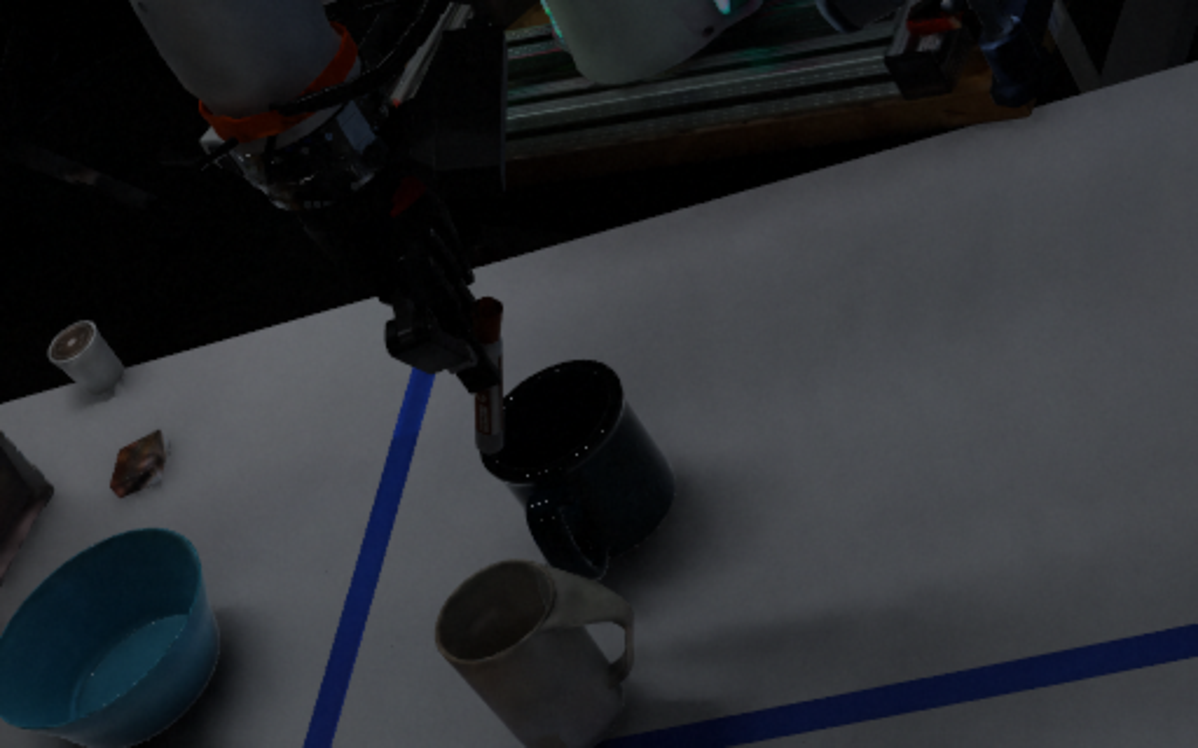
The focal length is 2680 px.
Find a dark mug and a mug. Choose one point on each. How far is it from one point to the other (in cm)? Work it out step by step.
Dark mug: pixel (597, 475), depth ~ 171.4 cm
Mug: pixel (511, 606), depth ~ 166.2 cm
Difference across the image ~ 9.6 cm
Depth difference = 171.4 - 166.2 = 5.2 cm
Distance = sqrt(difference across the image**2 + depth difference**2) = sqrt(9.6**2 + 5.2**2) = 10.9 cm
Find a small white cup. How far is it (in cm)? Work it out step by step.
Pixel: (83, 354)
Edges: (62, 332), (115, 385)
Span in pixels = sqrt((115 - 62)**2 + (385 - 332)**2) = 75 px
True span ~ 6.3 cm
Distance from the camera = focal length * true span / span in pixels = 2680 * 6.3 / 75 = 225.1 cm
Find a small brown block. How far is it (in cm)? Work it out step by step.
Pixel: (143, 473)
Edges: (110, 480), (165, 452)
Span in pixels = sqrt((165 - 110)**2 + (480 - 452)**2) = 62 px
True span ~ 4.8 cm
Distance from the camera = focal length * true span / span in pixels = 2680 * 4.8 / 62 = 207.5 cm
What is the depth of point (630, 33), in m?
1.989
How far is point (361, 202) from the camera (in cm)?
147.9
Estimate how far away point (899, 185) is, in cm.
189.1
